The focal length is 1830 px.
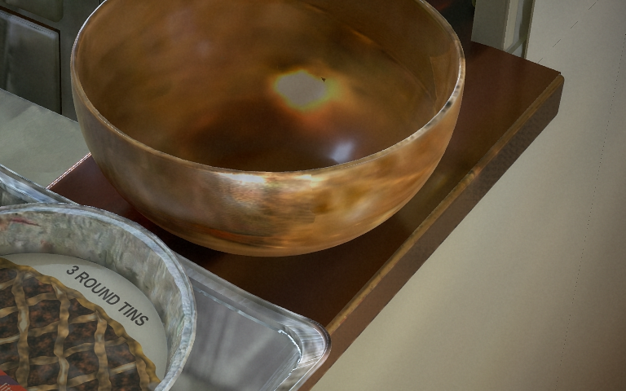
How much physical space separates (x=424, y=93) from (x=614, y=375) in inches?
43.34

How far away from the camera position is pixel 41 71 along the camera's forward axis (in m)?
2.25

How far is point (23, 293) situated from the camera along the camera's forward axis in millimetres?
1198

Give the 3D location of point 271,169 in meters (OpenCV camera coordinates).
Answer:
(-0.031, -0.020, 1.356)

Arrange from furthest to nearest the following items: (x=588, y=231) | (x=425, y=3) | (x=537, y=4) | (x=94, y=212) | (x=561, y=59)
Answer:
(x=588, y=231)
(x=561, y=59)
(x=537, y=4)
(x=425, y=3)
(x=94, y=212)

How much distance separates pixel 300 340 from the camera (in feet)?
3.75

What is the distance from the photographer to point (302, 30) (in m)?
1.39

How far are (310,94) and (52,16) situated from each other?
85.3cm

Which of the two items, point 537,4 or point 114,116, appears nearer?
point 114,116

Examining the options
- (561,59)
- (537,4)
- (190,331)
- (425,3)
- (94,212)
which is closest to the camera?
(190,331)

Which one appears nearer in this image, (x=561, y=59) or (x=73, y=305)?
(x=73, y=305)

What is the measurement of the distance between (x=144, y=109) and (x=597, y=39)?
535mm

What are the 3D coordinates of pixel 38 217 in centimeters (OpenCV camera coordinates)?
(-18.2, 1.4, 121.5)

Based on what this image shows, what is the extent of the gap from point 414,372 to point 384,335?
0.12 metres

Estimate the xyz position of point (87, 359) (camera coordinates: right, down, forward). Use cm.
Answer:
(-14.2, 10.4, 115.4)

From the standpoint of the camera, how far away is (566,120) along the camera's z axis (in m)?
1.72

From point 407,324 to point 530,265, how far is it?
0.30 meters

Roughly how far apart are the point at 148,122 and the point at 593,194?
70.1 centimetres

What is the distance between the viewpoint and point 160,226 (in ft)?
4.05

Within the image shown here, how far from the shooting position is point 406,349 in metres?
1.56

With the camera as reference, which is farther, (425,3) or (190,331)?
(425,3)

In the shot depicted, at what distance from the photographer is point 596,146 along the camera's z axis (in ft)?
6.06

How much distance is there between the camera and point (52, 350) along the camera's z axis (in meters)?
1.16
